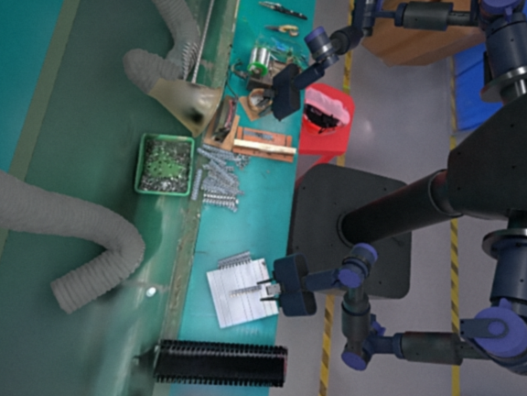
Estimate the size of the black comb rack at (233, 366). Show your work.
True size ≈ 39.6 cm
Edges: (153, 360), (286, 365)
Size in pixels = √((286 − 153)² + (365 − 360)²) = 133 px
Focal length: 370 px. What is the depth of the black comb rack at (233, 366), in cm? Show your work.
Depth = focal length × true size ÷ size in pixels = 370 × 39.6 ÷ 133 = 110.2 cm
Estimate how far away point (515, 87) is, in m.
0.942
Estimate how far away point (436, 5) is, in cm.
110.9
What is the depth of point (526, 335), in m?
0.719
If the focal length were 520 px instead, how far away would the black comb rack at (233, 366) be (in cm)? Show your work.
Depth = focal length × true size ÷ size in pixels = 520 × 39.6 ÷ 133 = 154.8 cm
